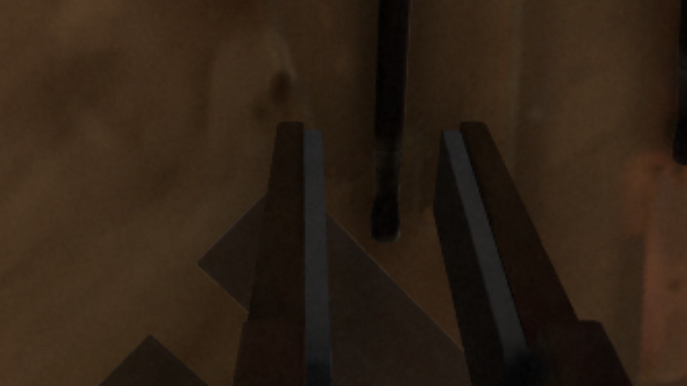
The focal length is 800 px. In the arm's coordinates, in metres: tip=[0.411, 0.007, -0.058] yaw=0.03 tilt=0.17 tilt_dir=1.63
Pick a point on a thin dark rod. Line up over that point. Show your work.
Thin dark rod: pixel (390, 157)
Where the gripper would land: (374, 144)
Gap right in the image ≈ 0.003 m
Gap up in the image ≈ -0.002 m
Image right, in the arm's axes = (cos(yaw), sin(yaw)) = (cos(0.03), sin(0.03)) = (1.000, 0.030)
Image up, in the arm's axes = (-sin(yaw), cos(yaw)) = (-0.030, 1.000)
Move = gap right × image right + gap up × image up = 0.003 × (1.000, 0.030) + (-0.002) × (-0.030, 1.000) = (0.003, -0.002) m
Target = tip + move = (0.411, 0.007) + (0.003, -0.002) = (0.414, 0.005) m
Distance to move = √(0.003² + (-0.002)²) = 0.004 m
Lined up to begin with (within 0.02 m)? 0.004 < 0.02, so yes
